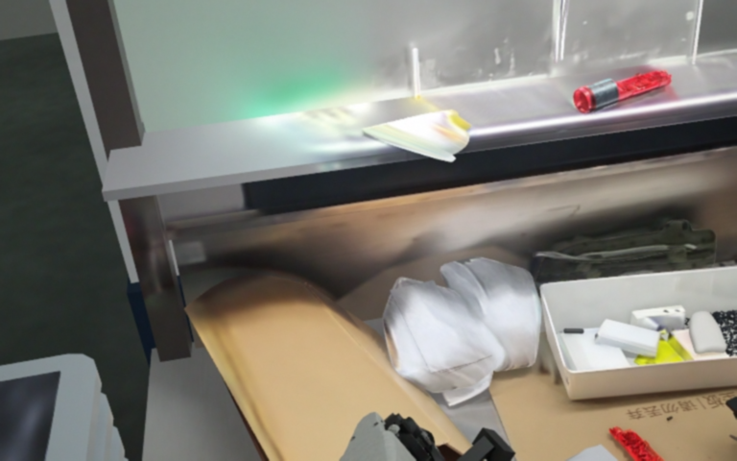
<question>How far away from the viewer does the white packaging at (x=419, y=299) sit?</question>
<answer>Approx. 1.43 m</answer>
<question>Where along the depth axis is the light grey rounded block at (x=711, y=340), counting from the camera?</question>
<answer>Approx. 1.37 m</answer>
<question>How far is the white packaging at (x=419, y=299) away from the white curved scrap at (x=416, y=133)?</question>
<answer>Approx. 0.33 m</answer>
<question>Give the depth of the white curved scrap at (x=416, y=133) relative to the camera.</question>
<answer>Approx. 1.22 m</answer>
<question>Work out how far the white rectangular block at (x=646, y=344) is from the camera's viewpoint.</question>
<answer>Approx. 1.39 m</answer>
<question>From this vantage point, how far off is the spot at (x=391, y=432)?</question>
<answer>Approx. 0.85 m</answer>
<question>what is distance of the spot at (x=254, y=332) to the camera</question>
<answer>Approx. 1.28 m</answer>
